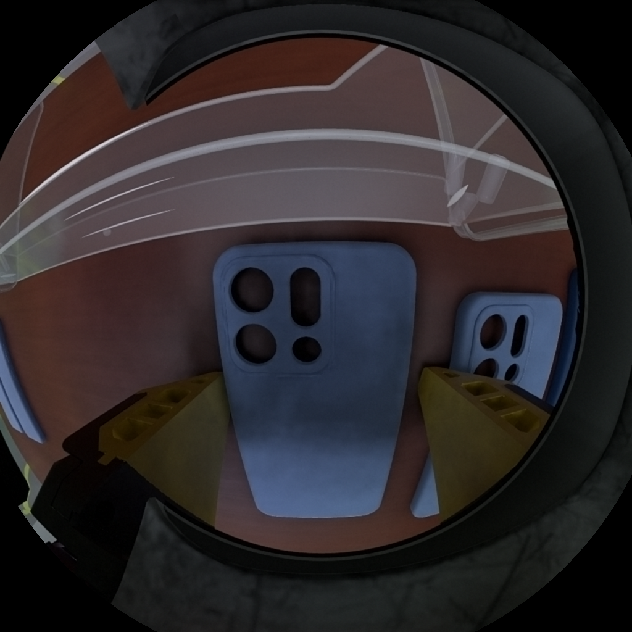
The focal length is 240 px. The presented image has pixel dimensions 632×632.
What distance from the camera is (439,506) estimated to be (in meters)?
0.065

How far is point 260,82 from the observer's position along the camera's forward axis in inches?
2.77

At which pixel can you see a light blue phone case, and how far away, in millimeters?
[351, 390], 89 millimeters

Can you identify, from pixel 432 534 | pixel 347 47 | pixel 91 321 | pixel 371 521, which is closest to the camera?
pixel 432 534

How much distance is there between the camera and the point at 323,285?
79mm

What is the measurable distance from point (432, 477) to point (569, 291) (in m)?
0.134

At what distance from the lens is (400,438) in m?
0.108

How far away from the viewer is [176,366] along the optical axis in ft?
0.326

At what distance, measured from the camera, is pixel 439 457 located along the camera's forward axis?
73 mm

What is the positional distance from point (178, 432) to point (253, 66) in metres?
0.150

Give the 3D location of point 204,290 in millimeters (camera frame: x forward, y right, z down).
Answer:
(92, -45, -10)

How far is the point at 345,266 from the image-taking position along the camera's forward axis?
7.9 cm

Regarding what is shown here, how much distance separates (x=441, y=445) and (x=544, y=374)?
0.083m

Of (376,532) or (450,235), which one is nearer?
(450,235)

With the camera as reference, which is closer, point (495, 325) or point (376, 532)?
point (495, 325)

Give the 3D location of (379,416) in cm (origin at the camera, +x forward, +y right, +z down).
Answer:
(9.2, 2.6, 4.1)

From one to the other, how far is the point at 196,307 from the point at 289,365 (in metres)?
0.046

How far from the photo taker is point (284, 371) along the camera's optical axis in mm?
86
